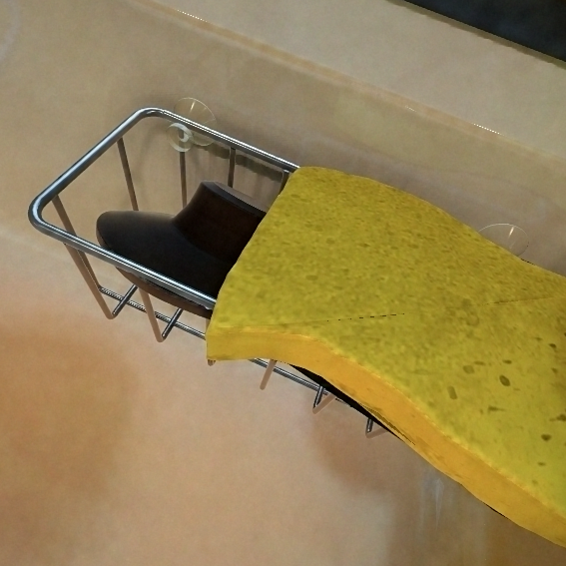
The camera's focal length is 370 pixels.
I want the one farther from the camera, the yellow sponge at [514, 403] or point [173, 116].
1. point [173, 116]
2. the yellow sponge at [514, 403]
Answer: 1
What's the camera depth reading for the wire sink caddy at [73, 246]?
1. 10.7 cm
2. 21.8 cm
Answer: 1
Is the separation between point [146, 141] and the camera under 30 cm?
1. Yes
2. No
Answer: 1
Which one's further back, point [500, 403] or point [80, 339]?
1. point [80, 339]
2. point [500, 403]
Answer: 1
